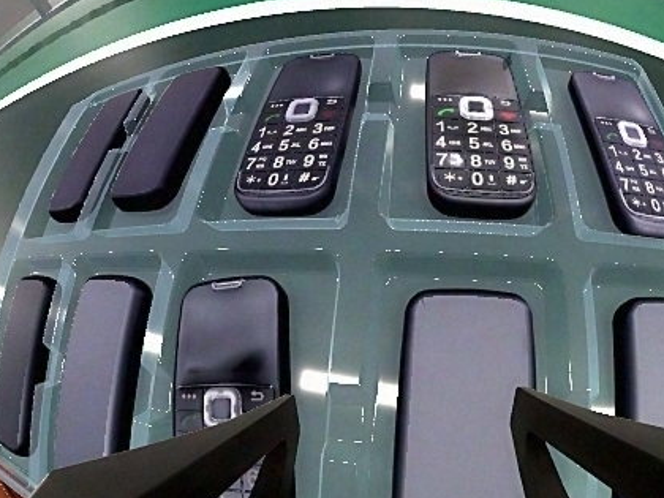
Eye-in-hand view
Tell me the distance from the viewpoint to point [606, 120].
About 15.8 centimeters.
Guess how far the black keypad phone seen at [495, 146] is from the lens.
About 16.2 centimeters.
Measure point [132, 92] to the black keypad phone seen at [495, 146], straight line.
About 27.8 centimeters.
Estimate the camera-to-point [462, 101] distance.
About 17.8 centimeters.
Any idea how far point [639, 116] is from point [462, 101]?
About 11.3 centimeters.
